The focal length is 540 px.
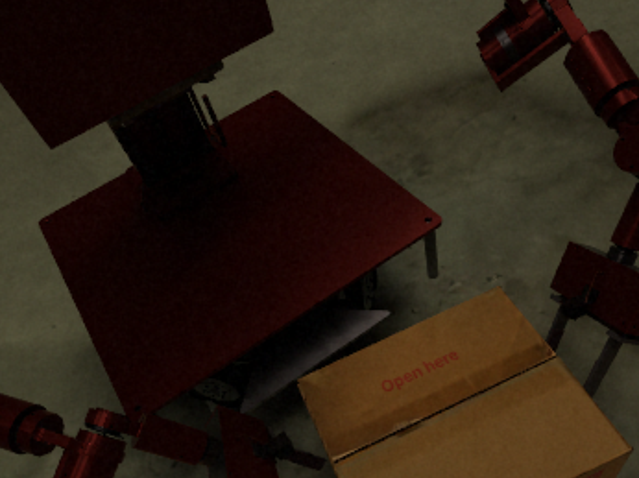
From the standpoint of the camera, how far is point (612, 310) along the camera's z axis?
0.674 metres

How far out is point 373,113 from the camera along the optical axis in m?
1.576

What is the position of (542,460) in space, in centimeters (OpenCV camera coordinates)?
(27.3, 27.1, 60.5)

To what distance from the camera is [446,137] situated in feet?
4.699

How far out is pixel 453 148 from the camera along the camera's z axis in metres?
1.395

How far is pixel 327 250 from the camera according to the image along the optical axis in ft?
2.895

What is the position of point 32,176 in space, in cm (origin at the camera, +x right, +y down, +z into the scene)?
(-86.5, -16.6, 175.6)

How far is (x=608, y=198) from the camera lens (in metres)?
1.164

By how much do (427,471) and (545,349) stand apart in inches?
9.37

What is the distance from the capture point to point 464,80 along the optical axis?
1.587 metres

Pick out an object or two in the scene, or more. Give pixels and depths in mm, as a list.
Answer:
- brown cardboard box (446,421): 663 mm

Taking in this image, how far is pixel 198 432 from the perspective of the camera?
63.5 centimetres
